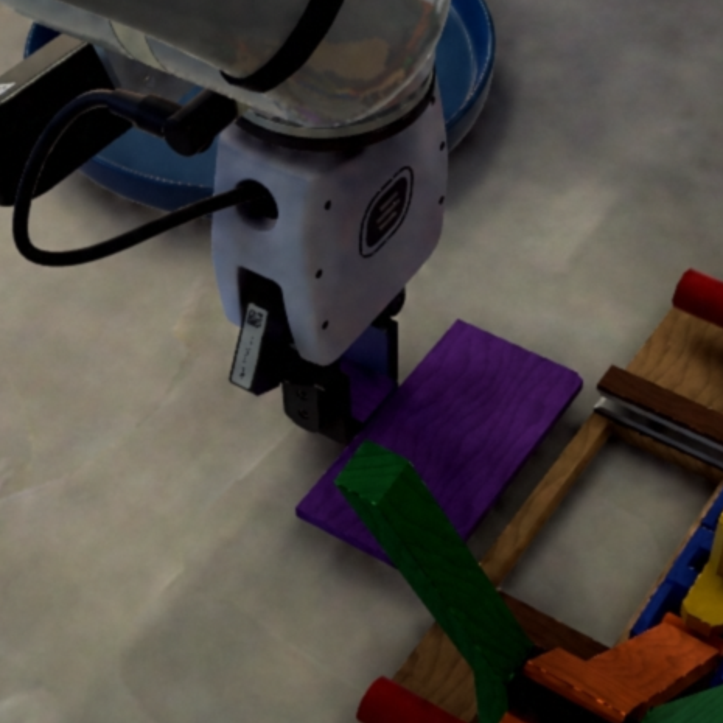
Can you see whether the strut near x=604, y=691 or point x=289, y=336 is farther from the camera? Return JSON. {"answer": "point x=289, y=336"}
Can you see whether point x=321, y=271 or point x=670, y=395 is farther from the camera? Return JSON. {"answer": "point x=670, y=395"}
Can you see whether point x=705, y=675 or point x=719, y=73 is farther from the camera? Return JSON. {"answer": "point x=719, y=73"}
What's the z-distance of point x=243, y=714 from the camera? (in inches) No need to be exact. Return JSON. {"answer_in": 23}
is point x=14, y=182 further away than 10 inches from cam
Return JSON. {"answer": true}
